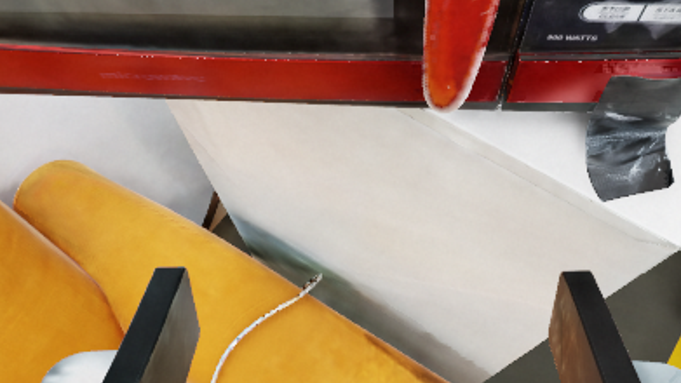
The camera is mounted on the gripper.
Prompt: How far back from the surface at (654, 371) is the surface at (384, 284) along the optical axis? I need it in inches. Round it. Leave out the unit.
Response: 27

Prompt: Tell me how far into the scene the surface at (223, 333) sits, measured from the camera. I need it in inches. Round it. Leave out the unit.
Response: 33

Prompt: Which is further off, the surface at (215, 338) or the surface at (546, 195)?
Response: surface at (215, 338)

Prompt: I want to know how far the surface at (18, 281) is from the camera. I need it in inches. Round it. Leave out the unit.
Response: 30

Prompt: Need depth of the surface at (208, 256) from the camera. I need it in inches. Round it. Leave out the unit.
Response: 34

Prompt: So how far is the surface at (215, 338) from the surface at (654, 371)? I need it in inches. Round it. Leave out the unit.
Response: 30

